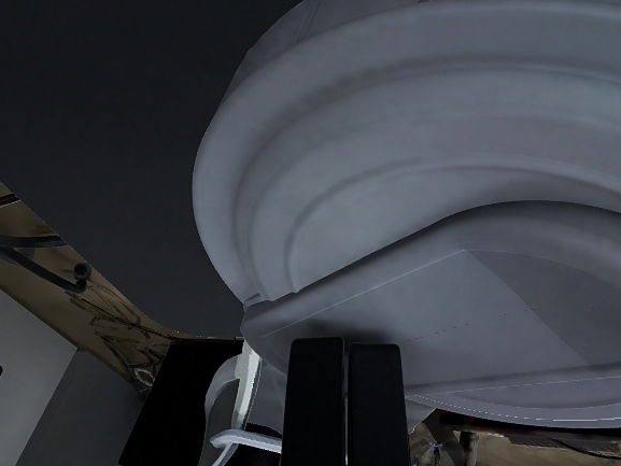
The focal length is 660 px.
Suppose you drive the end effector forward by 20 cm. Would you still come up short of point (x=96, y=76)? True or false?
true

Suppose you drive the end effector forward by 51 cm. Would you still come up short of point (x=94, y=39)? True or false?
false

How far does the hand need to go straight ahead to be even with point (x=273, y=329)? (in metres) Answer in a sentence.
Measured along the approach axis, the fingertips are short of point (x=273, y=329) by 0.007 m.

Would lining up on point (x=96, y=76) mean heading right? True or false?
false

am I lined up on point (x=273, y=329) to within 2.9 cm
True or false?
true

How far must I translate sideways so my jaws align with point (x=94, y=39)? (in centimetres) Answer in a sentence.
The side-to-side move that centers the gripper on point (x=94, y=39) is 14.4 cm left.

